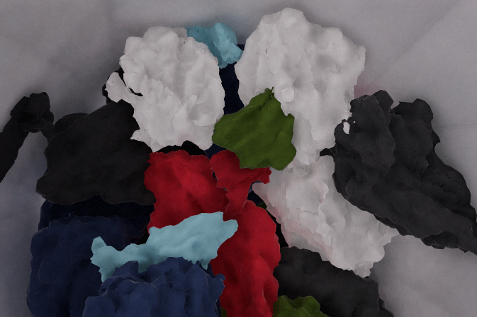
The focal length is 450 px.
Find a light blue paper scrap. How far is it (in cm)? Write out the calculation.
Pixel: (190, 235)
Edge pixels: (97, 265), (233, 234)
Apparent span = √((233 - 97)² + (265 - 234)²) = 139 px
True span ≈ 4.3 cm
Distance = focal length × true span / apparent span = 450 × 4.3 / 139 = 13.9 cm
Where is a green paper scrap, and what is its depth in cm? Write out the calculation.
Pixel: (256, 144)
Edge pixels: (239, 109), (282, 170)
Apparent span = √((282 - 239)² + (170 - 109)²) = 75 px
True span ≈ 2.6 cm
Distance = focal length × true span / apparent span = 450 × 2.6 / 75 = 15.6 cm
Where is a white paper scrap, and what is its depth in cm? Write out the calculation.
Pixel: (168, 83)
Edge pixels: (162, 26), (167, 145)
Apparent span = √((167 - 162)² + (145 - 26)²) = 119 px
True span ≈ 4.6 cm
Distance = focal length × true span / apparent span = 450 × 4.6 / 119 = 17.4 cm
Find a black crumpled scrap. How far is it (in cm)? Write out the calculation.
Pixel: (379, 170)
Edge pixels: (357, 207), (447, 165)
Apparent span = √((447 - 357)² + (207 - 165)²) = 99 px
True span ≈ 3.6 cm
Distance = focal length × true span / apparent span = 450 × 3.6 / 99 = 16.4 cm
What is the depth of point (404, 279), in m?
0.19
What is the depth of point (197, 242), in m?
0.14
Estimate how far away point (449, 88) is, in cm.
14.7
